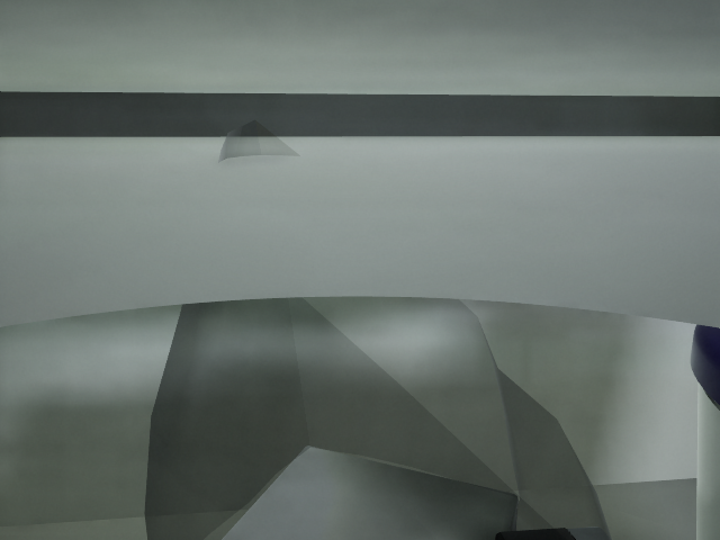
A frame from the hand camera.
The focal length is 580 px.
Query: What's the z-distance of point x=592, y=326 from the camera (millimetres)?
Result: 280 mm.
Query: Of point x=516, y=306 and point x=716, y=33, which lies nearer to the camera?
Result: point x=716, y=33
Query: Could you tell me how far apart point x=681, y=417 and point x=575, y=357 really are (millimetres)?
Result: 71 mm or so.
